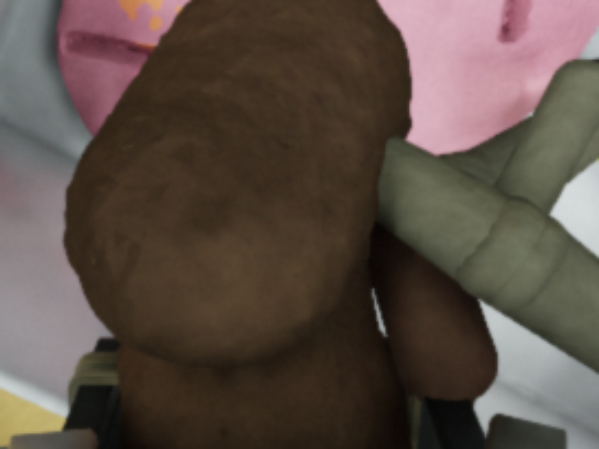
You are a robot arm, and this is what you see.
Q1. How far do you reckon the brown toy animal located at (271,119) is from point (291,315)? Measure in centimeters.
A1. Around 2.2 centimeters

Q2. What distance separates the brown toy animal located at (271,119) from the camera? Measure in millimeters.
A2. Around 94 millimeters

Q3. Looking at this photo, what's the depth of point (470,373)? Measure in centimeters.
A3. Around 12.1 centimeters

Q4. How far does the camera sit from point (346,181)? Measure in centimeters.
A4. Around 9.9 centimeters

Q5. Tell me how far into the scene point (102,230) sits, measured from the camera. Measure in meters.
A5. Around 0.092 meters

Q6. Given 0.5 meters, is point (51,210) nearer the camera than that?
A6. Yes

